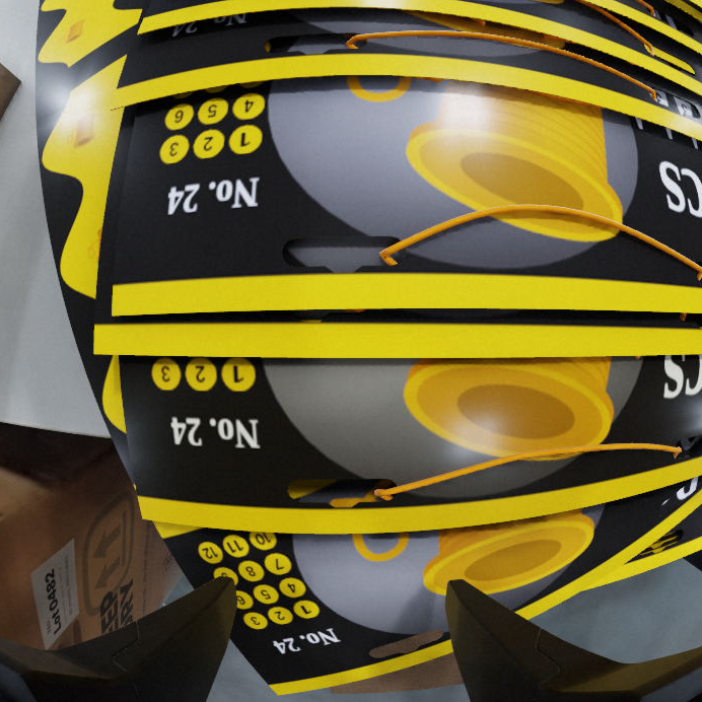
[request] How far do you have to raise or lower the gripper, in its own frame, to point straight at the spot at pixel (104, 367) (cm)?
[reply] up: 6.3cm
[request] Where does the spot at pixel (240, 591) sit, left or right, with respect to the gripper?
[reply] left
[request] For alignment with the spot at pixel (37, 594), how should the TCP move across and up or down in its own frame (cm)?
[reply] left: 28.7cm, then down: 16.3cm
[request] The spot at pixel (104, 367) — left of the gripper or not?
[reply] yes
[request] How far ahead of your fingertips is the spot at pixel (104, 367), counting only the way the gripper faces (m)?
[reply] 0.011m
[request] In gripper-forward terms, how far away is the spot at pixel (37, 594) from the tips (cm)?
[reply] 12.6cm
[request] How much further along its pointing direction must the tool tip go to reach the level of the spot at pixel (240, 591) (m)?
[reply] 0.012m
